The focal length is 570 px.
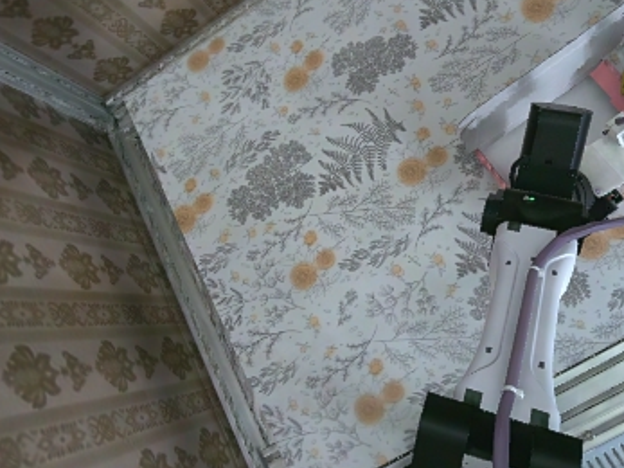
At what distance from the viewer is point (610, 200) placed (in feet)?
1.963

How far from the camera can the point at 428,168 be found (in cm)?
79.8

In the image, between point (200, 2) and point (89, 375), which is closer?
point (89, 375)

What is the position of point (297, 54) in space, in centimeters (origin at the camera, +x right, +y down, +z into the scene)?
(-2.3, -28.3, 88.7)

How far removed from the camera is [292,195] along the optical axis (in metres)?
0.857

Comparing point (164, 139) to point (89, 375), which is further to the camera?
point (164, 139)

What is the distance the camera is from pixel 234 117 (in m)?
0.906

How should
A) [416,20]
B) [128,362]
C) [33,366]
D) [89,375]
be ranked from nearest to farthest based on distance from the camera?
[33,366] → [89,375] → [128,362] → [416,20]

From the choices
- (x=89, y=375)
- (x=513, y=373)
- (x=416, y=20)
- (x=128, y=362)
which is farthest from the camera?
(x=416, y=20)

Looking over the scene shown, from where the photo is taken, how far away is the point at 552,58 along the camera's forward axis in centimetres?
59.5

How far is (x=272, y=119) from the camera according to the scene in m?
0.885

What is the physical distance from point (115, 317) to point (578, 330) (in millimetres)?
602

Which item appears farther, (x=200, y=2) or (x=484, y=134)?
(x=200, y=2)

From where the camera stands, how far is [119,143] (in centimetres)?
103.9

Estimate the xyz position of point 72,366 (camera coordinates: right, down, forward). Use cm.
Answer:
(-27.0, 14.9, 66.6)

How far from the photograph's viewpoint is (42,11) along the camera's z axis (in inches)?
31.45

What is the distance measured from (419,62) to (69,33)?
52.7 cm

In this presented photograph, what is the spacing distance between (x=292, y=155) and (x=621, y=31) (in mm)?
467

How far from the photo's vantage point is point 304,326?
0.824 metres

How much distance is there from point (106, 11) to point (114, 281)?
15.87 inches

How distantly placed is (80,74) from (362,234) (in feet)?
1.776

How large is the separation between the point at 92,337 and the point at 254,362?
0.229 meters

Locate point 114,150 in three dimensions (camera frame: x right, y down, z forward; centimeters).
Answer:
(-35.4, -15.1, 103.0)
